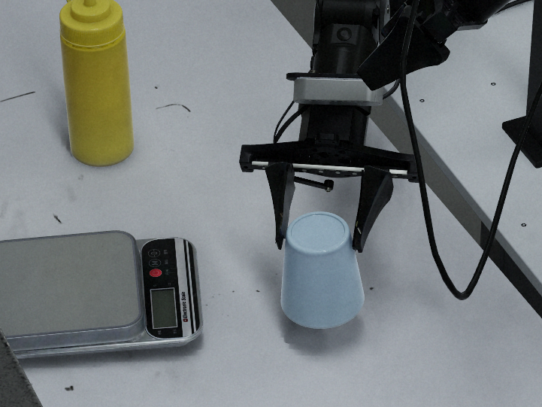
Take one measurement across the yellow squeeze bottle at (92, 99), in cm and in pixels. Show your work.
Physical span: about 6.4 cm
Edges: (65, 102), (130, 96)
Span in the image = sqrt((130 - 65)^2 + (102 - 96)^2) = 65 px
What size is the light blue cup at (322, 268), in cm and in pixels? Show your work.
Physical span: about 10.3 cm
Edges: (322, 211), (322, 328)
Span in the image = 328 - 211 = 117 px
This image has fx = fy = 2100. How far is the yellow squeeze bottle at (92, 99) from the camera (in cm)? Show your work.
Distance = focal length * physical span / span in the image = 2100 * 6.4 / 65 = 206.8 cm
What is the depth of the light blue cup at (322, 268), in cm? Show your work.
Distance = focal length * physical span / span in the image = 2100 * 10.3 / 117 = 184.9 cm
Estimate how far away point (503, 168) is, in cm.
207.8
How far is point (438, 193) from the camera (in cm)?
322.8
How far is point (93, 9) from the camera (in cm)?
200.2
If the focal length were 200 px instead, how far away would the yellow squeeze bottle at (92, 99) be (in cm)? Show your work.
Distance = focal length * physical span / span in the image = 200 * 6.4 / 65 = 19.7 cm
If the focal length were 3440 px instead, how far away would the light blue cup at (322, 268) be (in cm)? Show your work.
Distance = focal length * physical span / span in the image = 3440 * 10.3 / 117 = 302.8 cm
